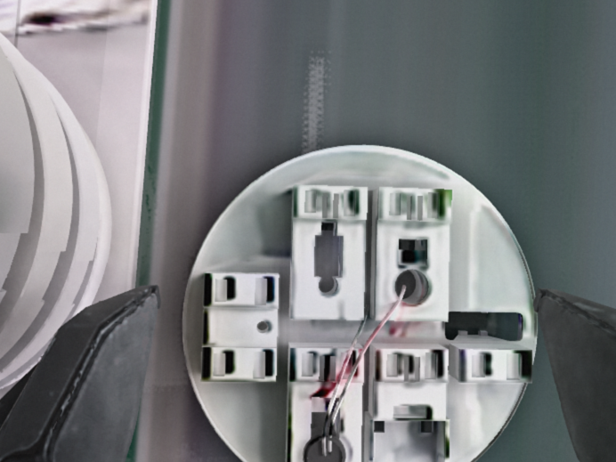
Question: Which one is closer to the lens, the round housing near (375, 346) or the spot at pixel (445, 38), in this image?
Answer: The round housing near (375, 346).

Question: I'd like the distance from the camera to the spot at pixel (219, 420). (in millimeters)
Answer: 155 millimeters.

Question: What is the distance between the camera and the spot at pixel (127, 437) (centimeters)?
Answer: 10.1 centimeters.

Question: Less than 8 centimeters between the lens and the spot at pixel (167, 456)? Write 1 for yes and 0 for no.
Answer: 0

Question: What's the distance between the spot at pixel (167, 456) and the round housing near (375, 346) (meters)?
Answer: 0.074 meters.

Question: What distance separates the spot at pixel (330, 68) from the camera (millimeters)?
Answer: 175 millimeters.

